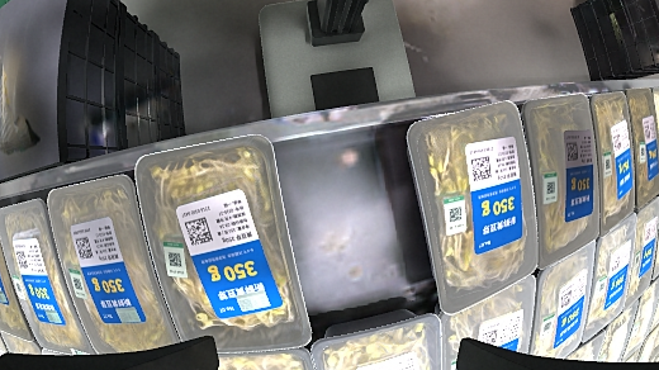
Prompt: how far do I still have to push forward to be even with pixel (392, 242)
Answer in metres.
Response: 0.194 metres

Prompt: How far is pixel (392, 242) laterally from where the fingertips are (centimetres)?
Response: 5.1 centimetres to the right

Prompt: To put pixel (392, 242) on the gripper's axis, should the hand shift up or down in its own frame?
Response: down

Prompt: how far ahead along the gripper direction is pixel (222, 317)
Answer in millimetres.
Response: 118 millimetres

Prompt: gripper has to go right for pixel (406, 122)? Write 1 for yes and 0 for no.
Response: 1

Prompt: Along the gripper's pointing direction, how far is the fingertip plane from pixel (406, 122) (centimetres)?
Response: 19.8 centimetres

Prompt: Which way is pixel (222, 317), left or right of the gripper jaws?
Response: left

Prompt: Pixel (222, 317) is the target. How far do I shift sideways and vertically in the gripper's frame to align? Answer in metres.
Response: 0.098 metres to the left; 0.062 metres down

